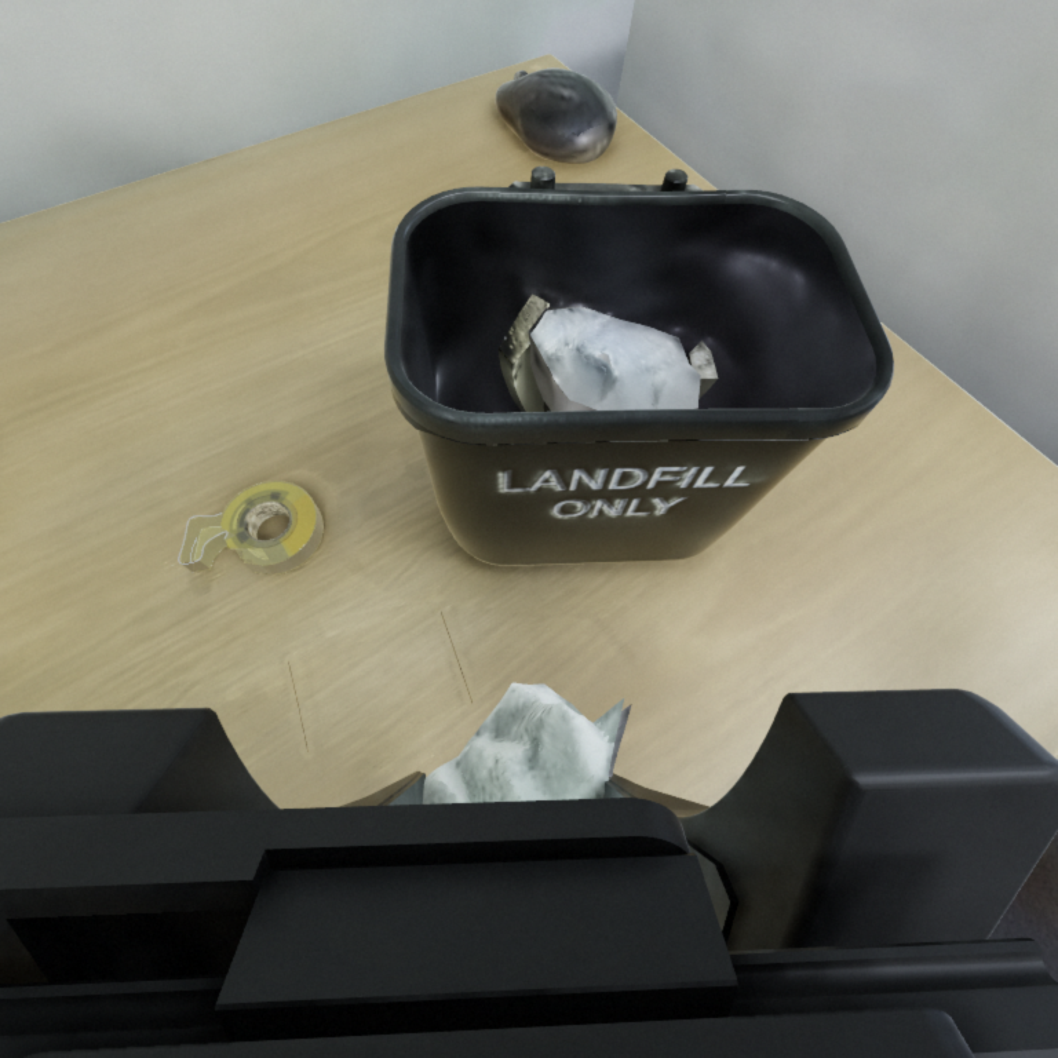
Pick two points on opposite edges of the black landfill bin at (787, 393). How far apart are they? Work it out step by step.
Physical size ≈ 19.0 cm
Opposite edges: (387, 370), (892, 355)
Apparent size = √((892 − 387)² + (370 − 355)²) = 505 px
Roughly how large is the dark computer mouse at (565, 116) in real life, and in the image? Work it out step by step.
Physical size ≈ 12.0 cm
Opposite edges: (494, 99), (615, 129)
Apparent size = √((615 − 494)² + (129 − 99)²) = 125 px
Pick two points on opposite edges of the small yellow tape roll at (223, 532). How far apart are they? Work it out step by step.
Physical size ≈ 7.7 cm
Opposite edges: (186, 526), (323, 528)
Apparent size = √((323 − 186)² + (528 − 526)²) = 137 px
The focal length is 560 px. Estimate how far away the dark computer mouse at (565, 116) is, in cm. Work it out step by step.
Distance = focal length × physical size ÷ apparent size = 560 × 12.0 ÷ 125 = 53.8 cm
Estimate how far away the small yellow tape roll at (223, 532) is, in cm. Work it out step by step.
Distance = focal length × physical size ÷ apparent size = 560 × 7.7 ÷ 137 = 31.5 cm
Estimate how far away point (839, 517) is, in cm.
37.0
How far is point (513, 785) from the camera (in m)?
0.132
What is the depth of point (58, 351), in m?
0.394
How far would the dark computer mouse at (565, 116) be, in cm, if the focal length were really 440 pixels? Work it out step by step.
Distance = focal length × physical size ÷ apparent size = 440 × 12.0 ÷ 125 = 42.2 cm
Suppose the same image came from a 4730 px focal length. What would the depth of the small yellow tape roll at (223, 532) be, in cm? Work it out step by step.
Distance = focal length × physical size ÷ apparent size = 4730 × 7.7 ÷ 137 = 265.8 cm
